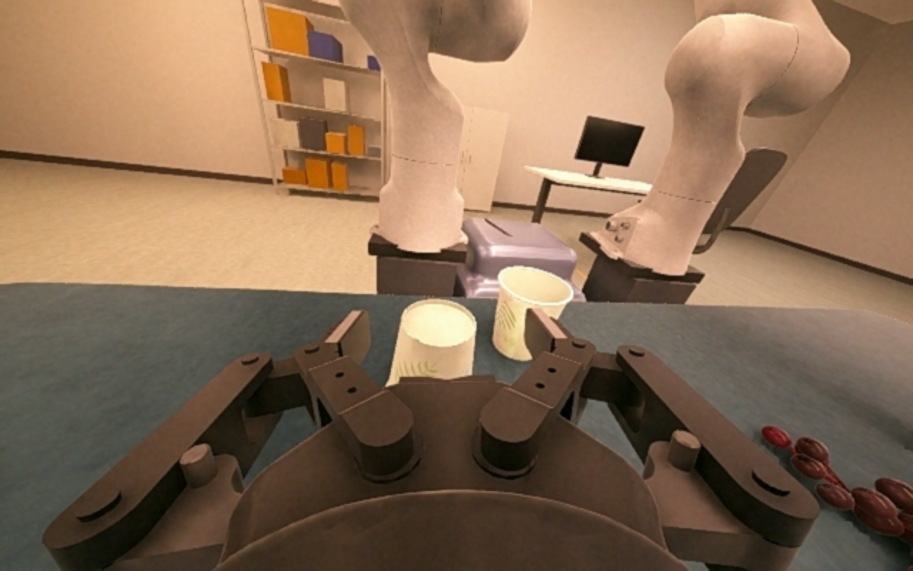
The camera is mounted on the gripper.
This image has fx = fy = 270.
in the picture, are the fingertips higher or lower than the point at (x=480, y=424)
The fingertips are higher in the picture.
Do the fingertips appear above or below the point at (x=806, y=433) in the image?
The fingertips appear above the point at (x=806, y=433) in the image.
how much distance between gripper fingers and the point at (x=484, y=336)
Distance is 17.3 cm.
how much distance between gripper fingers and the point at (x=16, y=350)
Distance is 36.3 cm.
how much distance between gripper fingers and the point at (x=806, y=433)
Distance is 38.1 cm.
